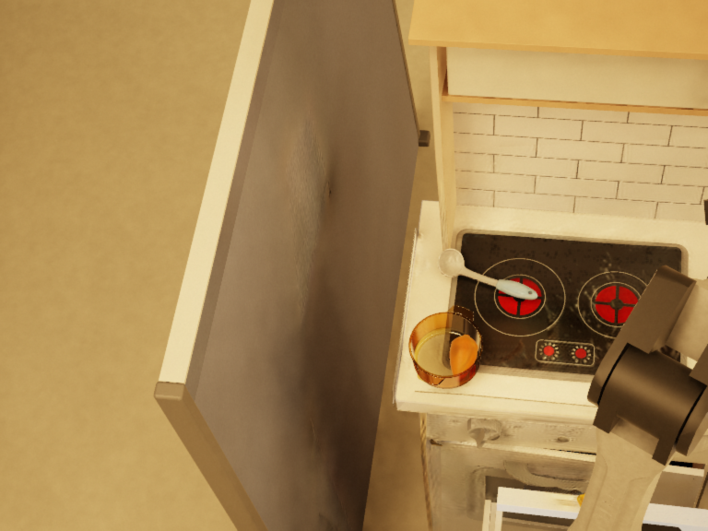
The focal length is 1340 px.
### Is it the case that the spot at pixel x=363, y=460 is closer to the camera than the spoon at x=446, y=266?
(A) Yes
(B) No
(B)

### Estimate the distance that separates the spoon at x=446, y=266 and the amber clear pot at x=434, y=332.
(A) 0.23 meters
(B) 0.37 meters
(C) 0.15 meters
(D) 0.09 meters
(D)

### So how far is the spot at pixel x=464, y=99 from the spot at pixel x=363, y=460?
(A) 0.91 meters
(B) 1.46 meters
(A)

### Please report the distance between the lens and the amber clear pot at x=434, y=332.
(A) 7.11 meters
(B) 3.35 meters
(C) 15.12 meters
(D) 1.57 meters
(D)

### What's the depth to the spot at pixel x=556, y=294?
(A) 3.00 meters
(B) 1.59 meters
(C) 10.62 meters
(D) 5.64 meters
(B)

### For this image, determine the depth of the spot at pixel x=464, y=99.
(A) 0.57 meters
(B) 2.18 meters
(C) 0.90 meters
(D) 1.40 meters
(D)

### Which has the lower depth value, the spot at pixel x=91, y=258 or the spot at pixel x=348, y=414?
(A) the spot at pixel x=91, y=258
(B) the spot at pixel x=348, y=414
(B)

